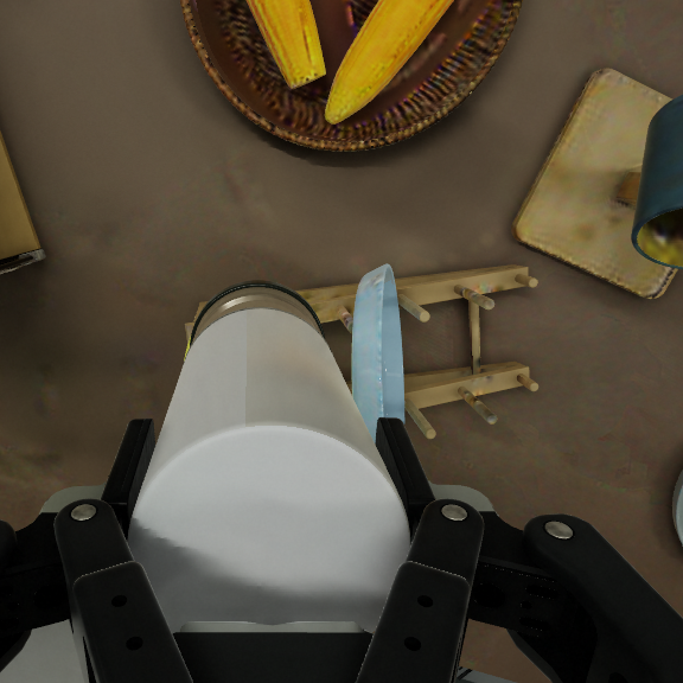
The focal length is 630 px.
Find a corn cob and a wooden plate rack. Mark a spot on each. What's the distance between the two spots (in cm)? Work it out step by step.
Corn cob: at (404, 23), depth ≈ 49.5 cm
Wooden plate rack: at (454, 388), depth ≈ 58.7 cm
Difference across the image ≈ 30.2 cm
Depth difference = 58.7 - 49.5 = 9.2 cm
Straight-line distance = sqrt(difference across the image^2 + depth difference^2) = sqrt(30.2^2 + 9.2^2) = 31.6 cm
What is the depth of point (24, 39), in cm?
54.4
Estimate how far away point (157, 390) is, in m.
0.62
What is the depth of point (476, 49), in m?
0.54
